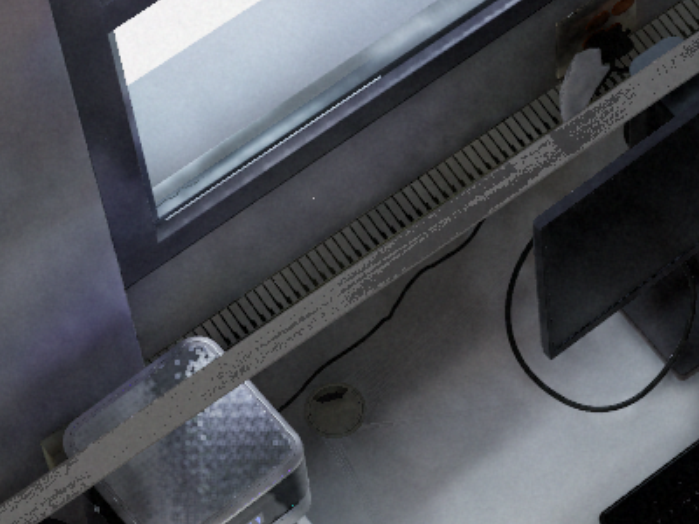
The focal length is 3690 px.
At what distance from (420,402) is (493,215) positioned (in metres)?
0.270

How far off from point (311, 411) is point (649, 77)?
2040 millimetres

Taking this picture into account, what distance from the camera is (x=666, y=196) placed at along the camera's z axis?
13.631ft

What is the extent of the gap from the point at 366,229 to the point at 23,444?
0.553 metres

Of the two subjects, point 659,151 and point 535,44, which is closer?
point 659,151

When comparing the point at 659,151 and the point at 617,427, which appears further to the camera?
the point at 617,427

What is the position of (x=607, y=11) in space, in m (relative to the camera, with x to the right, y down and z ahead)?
(0.309, -0.301, 4.424)

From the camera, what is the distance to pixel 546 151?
2447mm

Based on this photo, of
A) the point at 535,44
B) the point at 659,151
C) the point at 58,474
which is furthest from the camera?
the point at 535,44

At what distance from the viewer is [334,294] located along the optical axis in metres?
2.409

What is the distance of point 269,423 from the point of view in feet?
12.869

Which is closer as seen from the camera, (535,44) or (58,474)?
(58,474)

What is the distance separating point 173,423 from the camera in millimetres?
2374

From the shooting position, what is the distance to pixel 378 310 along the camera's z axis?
14.864 feet

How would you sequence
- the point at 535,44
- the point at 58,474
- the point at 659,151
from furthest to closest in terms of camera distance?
the point at 535,44 > the point at 659,151 > the point at 58,474

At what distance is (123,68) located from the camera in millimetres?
3830

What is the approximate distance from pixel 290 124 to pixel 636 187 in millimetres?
401

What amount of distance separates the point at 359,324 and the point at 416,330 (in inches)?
2.82

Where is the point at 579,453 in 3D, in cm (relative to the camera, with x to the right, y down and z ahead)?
(27.5, 22.9, 442.6)

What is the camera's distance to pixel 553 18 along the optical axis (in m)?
4.359

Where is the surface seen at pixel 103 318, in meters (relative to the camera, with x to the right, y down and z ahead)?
(-0.266, 0.061, 3.991)

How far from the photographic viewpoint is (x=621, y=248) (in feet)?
13.715

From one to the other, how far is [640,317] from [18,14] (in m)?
1.291
